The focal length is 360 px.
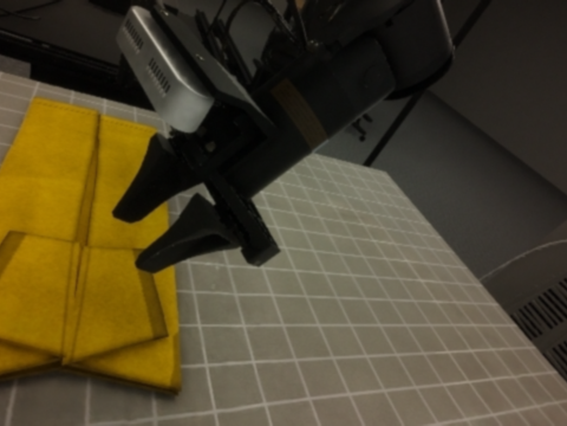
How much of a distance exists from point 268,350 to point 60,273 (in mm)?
204

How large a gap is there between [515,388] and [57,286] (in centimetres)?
55.2

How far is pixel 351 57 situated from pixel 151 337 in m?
0.257

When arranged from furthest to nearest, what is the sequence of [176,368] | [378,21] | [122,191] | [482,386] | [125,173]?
[482,386], [125,173], [122,191], [176,368], [378,21]

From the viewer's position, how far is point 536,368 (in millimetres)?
558

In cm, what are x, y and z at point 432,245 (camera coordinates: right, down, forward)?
(27.6, 6.1, 71.3)

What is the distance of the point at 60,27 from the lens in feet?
2.395

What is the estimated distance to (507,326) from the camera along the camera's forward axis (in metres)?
0.613

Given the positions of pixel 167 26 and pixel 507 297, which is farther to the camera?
pixel 507 297

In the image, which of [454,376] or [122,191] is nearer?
[122,191]

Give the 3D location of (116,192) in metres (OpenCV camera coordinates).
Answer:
(-0.195, -0.024, 0.404)

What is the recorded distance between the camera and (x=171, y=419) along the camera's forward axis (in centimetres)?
26.8

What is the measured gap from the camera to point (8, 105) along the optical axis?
441mm

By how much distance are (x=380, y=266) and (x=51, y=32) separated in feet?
2.539

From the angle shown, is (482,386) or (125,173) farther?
(482,386)

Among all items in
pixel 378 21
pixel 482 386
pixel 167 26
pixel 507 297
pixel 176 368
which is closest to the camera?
pixel 167 26

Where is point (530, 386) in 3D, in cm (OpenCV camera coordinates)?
(32.4, 22.9, 51.8)

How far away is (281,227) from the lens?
525 mm

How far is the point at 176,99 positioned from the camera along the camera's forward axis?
17.2 cm

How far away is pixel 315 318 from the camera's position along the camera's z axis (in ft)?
1.382

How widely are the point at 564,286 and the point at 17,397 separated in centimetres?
110.2

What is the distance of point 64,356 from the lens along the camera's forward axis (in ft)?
0.819

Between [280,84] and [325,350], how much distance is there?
283mm
